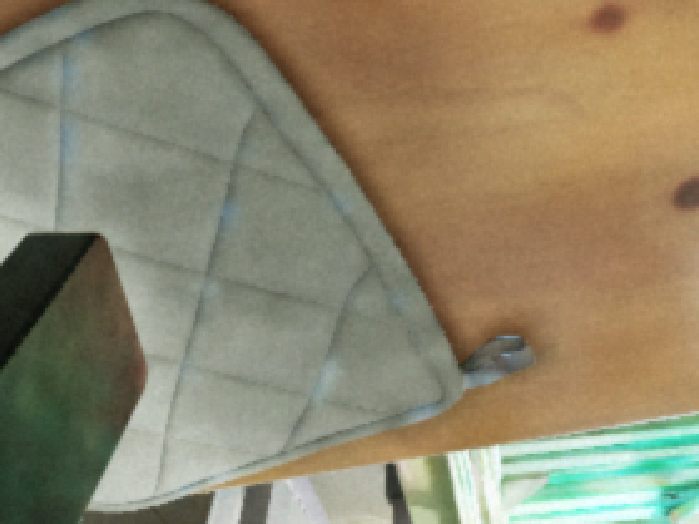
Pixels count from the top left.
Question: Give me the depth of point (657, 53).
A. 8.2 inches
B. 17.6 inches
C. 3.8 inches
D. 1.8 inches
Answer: A

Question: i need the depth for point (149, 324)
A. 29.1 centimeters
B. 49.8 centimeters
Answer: A

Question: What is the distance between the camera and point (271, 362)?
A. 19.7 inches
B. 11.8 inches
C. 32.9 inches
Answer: B

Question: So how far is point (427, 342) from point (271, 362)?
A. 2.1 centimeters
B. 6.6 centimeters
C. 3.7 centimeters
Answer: B

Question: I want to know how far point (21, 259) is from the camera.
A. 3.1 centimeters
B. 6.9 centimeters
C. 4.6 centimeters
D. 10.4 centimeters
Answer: B

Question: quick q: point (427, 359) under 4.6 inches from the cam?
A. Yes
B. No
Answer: B

